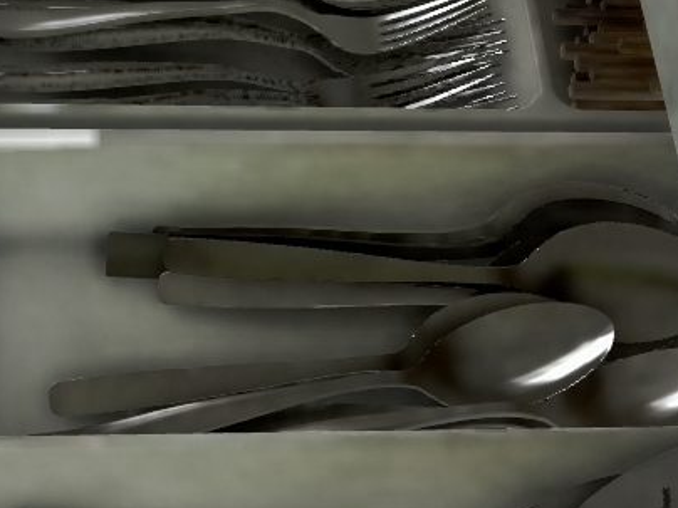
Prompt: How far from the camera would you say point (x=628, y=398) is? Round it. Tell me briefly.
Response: About 61 centimeters.

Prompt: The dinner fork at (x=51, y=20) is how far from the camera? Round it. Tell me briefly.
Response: 69 centimeters from the camera.

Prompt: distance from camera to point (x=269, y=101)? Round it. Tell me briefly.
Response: Its depth is about 68 centimeters.

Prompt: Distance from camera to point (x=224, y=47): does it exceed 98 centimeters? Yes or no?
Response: no

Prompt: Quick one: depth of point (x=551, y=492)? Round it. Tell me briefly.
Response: Approximately 59 centimeters.

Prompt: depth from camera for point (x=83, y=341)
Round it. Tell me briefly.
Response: Depth: 62 centimeters.

